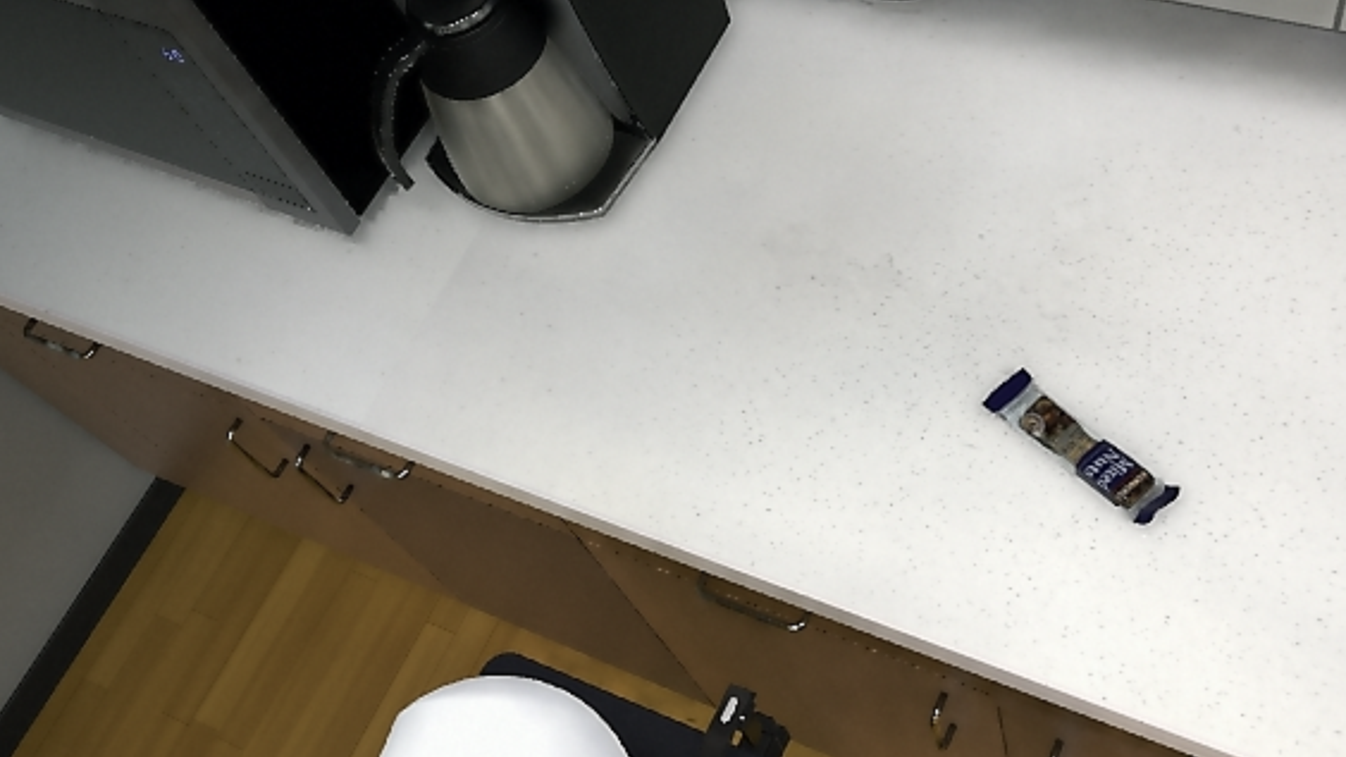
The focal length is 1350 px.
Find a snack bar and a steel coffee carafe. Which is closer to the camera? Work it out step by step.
Snack bar: at (1120, 483), depth ≈ 99.1 cm
Steel coffee carafe: at (485, 77), depth ≈ 111.2 cm
Depths: 99.1 < 111.2
Answer: snack bar
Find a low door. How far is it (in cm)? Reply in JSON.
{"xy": [576, 591], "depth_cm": 155.3}
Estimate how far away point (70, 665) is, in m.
2.211
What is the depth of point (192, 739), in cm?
210.5
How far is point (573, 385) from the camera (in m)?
1.160
